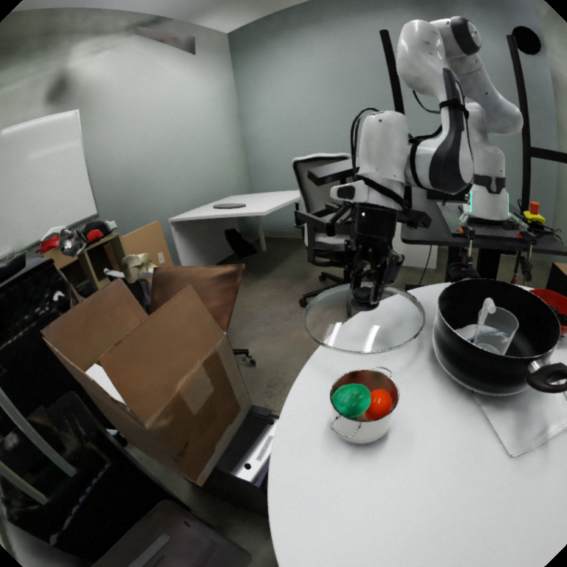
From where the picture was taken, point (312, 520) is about twenty-two centimetres away.
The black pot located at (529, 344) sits thirty-six centimetres from the camera.
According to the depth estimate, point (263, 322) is one hundred eighty-six centimetres from the camera.
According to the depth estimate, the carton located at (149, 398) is thirty-six centimetres from the camera.
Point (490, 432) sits twenty-six centimetres from the camera.
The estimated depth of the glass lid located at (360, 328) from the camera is forty-four centimetres.
